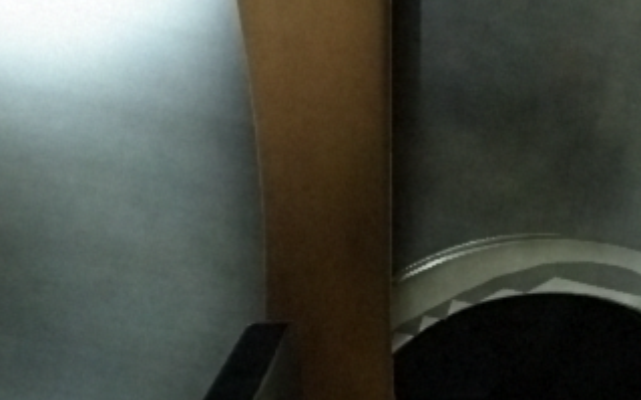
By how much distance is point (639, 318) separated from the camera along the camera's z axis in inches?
4.83

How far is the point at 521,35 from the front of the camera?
95mm

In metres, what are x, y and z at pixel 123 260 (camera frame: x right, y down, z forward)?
(-0.034, 0.010, 0.125)

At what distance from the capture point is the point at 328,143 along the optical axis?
9.8 cm

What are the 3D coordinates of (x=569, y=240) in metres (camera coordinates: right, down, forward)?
(0.049, 0.008, 0.108)

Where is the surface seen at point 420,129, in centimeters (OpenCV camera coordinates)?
(1.9, -1.3, 10.6)

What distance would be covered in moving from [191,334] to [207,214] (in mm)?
26

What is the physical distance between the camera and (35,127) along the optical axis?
0.384 feet

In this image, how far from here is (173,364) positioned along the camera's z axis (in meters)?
0.132

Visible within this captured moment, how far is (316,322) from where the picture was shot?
0.366 ft

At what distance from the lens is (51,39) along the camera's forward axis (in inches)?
4.35

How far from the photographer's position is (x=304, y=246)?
0.348 feet

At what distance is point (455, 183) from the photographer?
0.108m
